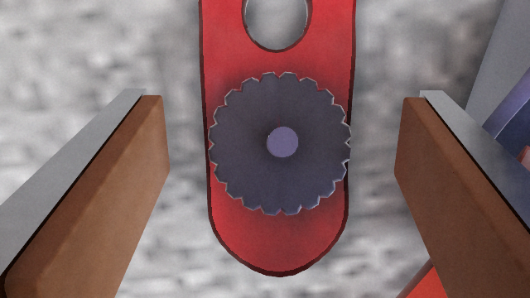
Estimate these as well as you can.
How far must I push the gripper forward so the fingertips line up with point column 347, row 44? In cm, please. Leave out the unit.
1.0
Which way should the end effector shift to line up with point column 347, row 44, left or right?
right
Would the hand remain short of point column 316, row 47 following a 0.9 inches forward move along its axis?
No.
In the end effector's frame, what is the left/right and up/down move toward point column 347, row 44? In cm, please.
right: 1.2 / up: 1.4
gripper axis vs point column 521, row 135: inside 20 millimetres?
No.
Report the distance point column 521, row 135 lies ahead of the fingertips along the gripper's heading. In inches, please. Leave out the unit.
0.5
